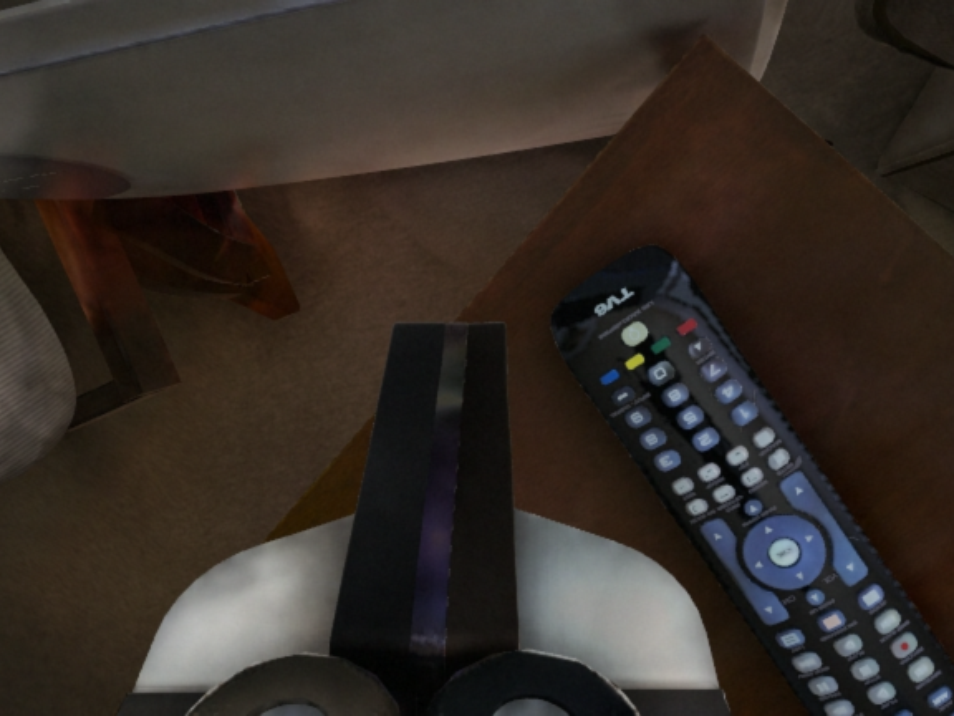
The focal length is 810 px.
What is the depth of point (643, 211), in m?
0.278
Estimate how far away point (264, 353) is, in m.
0.996
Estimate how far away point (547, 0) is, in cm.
23.5
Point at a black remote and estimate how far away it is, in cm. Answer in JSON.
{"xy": [875, 658], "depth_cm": 25.8}
